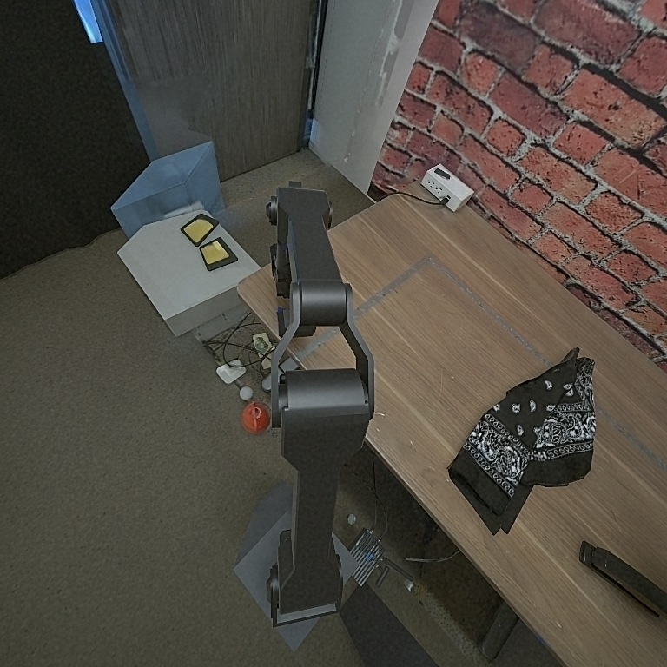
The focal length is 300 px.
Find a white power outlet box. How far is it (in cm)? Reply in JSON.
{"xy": [449, 188], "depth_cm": 85.6}
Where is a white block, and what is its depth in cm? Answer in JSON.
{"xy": [163, 254], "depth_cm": 139.8}
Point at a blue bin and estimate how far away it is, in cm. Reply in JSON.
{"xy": [197, 166], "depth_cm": 151.2}
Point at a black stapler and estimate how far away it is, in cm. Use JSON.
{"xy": [599, 557], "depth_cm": 52.5}
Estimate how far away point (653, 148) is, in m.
0.582
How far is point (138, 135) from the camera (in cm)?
138.7
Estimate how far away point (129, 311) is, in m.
1.444
